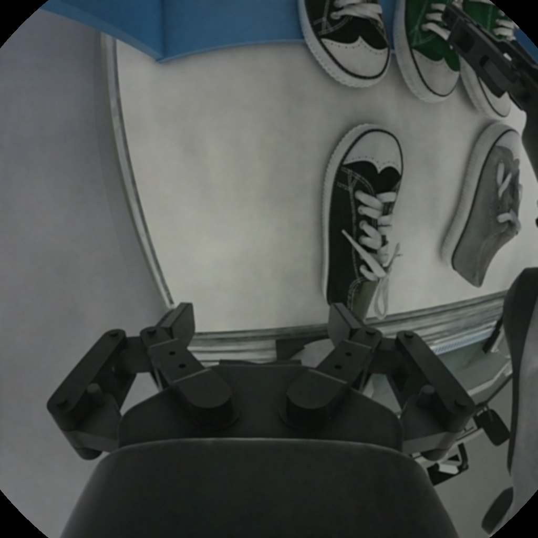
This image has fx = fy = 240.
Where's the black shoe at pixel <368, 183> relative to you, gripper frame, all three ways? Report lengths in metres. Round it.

0.11 right, 0.10 up, 0.09 forward

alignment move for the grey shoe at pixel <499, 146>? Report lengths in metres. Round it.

0.33 right, 0.18 up

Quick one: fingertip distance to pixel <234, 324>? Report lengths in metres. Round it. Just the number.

0.25

